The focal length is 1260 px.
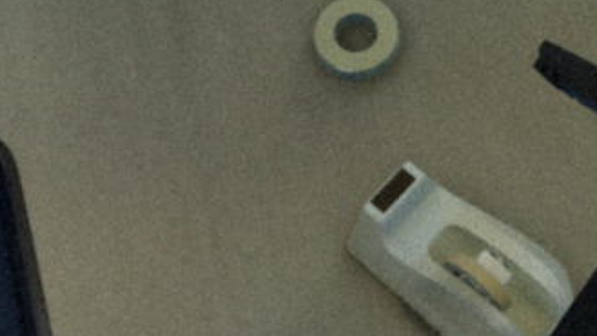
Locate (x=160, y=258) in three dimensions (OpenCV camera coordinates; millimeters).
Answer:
(-72, 48, 664)

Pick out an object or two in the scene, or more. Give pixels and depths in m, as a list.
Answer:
- tape roll [367,59]: 0.681 m

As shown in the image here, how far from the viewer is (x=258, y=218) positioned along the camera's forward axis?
66.7 cm

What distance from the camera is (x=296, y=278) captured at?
0.652 meters

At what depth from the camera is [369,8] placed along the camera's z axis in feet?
2.272

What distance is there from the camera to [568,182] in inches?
25.79

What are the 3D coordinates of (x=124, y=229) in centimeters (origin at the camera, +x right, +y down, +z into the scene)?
(-9.2, 3.3, 67.3)

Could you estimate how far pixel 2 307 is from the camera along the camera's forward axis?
26.11 inches

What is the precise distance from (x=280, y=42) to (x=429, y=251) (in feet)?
0.536

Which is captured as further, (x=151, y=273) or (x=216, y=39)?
(x=216, y=39)

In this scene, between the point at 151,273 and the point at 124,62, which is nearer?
the point at 151,273

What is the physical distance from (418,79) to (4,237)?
0.777 ft

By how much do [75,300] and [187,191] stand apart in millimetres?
81

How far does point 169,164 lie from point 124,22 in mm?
92

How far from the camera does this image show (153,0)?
0.723 meters

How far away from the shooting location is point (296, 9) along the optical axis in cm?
71.1

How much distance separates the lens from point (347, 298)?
0.645 meters

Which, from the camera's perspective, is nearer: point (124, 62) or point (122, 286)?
point (122, 286)
